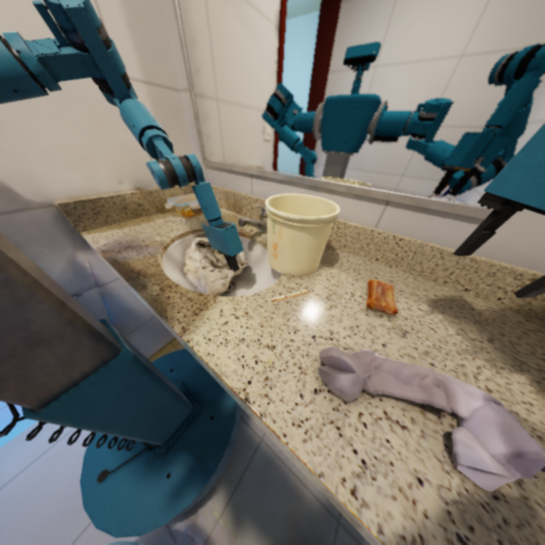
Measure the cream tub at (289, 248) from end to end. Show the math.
True size: about 25.2 cm
Opposite edges: (302, 194), (302, 275)
Size in the image = 275 - 194 = 81 px
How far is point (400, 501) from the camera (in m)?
0.184
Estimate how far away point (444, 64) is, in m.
0.316
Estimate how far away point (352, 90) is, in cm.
40.3
